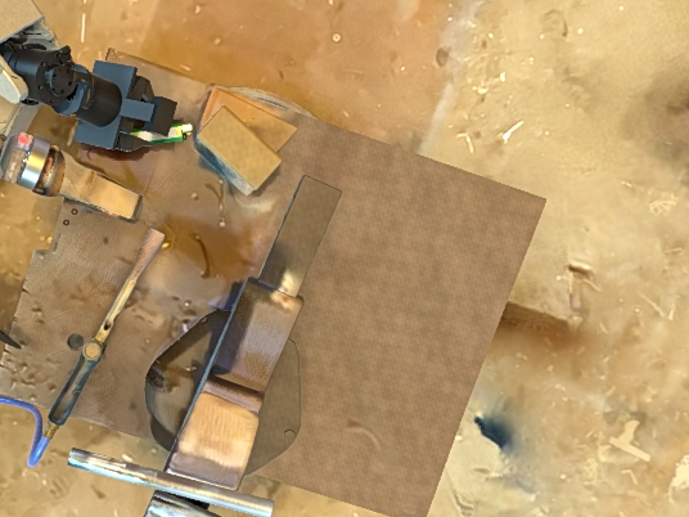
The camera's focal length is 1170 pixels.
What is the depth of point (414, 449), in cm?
160.0
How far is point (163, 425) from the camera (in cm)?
158.5
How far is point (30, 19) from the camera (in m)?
1.31
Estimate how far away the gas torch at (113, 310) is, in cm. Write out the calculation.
Real span ≈ 31.5 cm
Opposite edges: (46, 438), (156, 230)
Apparent span = √((156 - 46)² + (438 - 230)²) = 235 px
Distance = focal length × real span / apparent span = 1170 × 31.5 / 235 = 156.8 cm
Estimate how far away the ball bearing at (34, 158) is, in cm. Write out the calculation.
Real span ≈ 6.4 cm
Opposite edges: (24, 187), (43, 137)
Apparent span = √((43 - 24)² + (187 - 137)²) = 53 px
Distance = focal length × real span / apparent span = 1170 × 6.4 / 53 = 141.3 cm
